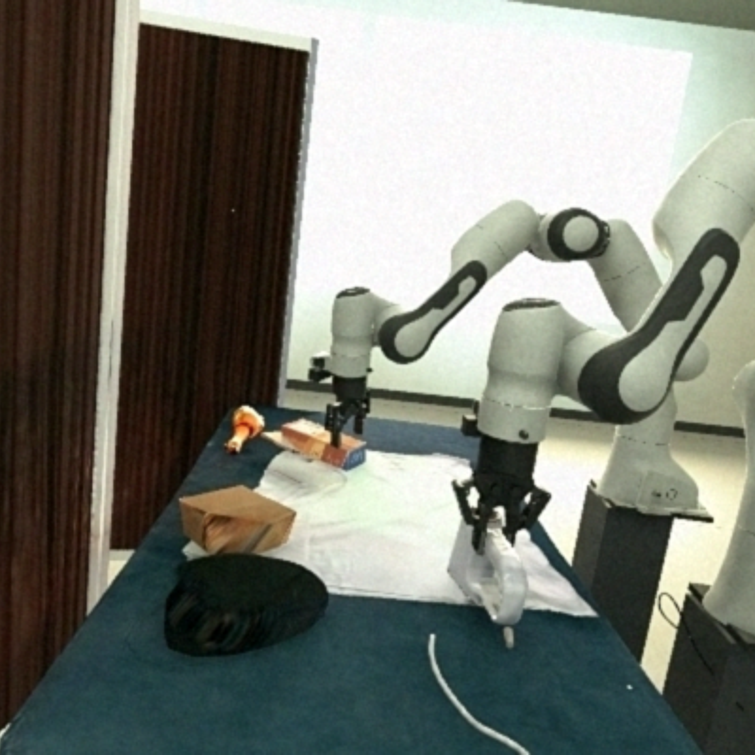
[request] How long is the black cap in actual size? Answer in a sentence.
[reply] The actual length of the black cap is close to 21.1 cm.
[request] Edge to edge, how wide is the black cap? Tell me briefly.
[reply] The width of the black cap is 12.0 cm.
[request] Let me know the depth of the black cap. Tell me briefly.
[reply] The depth at the black cap is 79.9 cm.
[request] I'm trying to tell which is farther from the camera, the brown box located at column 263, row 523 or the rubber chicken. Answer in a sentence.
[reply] In terms of distance to the camera, between the brown box located at column 263, row 523 and the rubber chicken the larger belongs to the rubber chicken.
